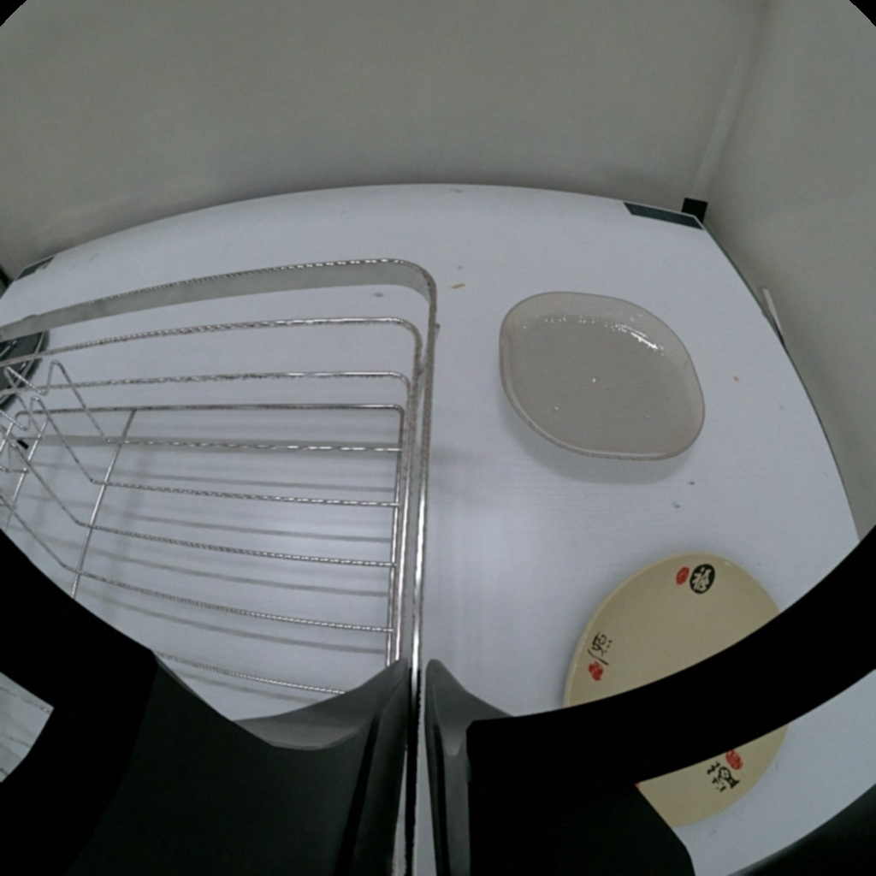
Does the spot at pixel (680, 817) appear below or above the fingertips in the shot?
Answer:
below
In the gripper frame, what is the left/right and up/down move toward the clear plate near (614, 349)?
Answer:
14 cm to the right; 5 cm up
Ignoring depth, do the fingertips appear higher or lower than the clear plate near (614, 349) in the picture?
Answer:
lower
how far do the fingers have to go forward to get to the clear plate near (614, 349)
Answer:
22 cm
